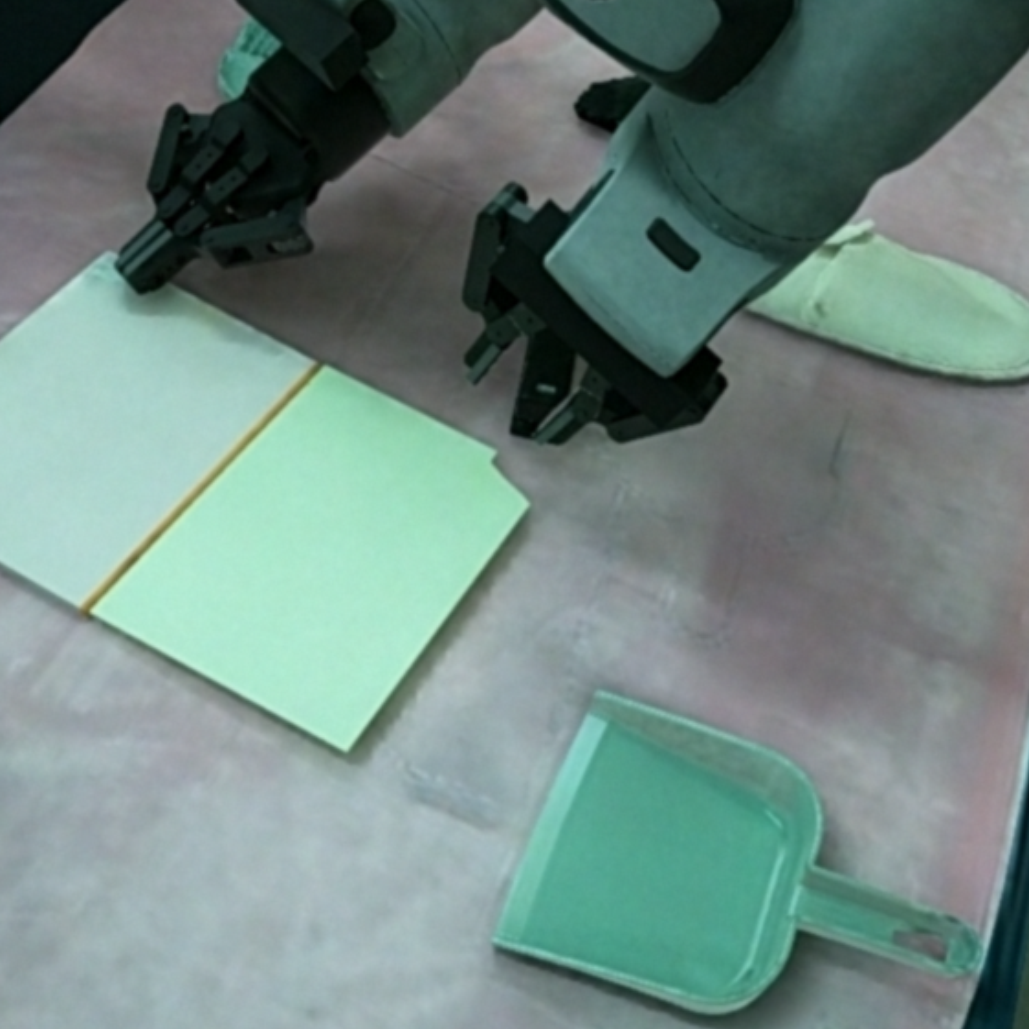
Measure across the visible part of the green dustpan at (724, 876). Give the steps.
Physical span ~ 21.1 cm
Opposite edges: (541, 815), (980, 962)
Span in pixels = sqrt((980 - 541)**2 + (962 - 815)**2) = 463 px
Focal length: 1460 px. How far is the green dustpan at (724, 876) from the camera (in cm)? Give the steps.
Depth = focal length * physical span / span in pixels = 1460 * 21.1 / 463 = 66.5 cm
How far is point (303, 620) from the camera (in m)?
0.731
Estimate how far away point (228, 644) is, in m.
0.717
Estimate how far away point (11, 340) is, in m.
0.810
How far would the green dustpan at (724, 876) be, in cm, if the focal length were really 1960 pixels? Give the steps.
Depth = focal length * physical span / span in pixels = 1960 * 21.1 / 463 = 89.3 cm
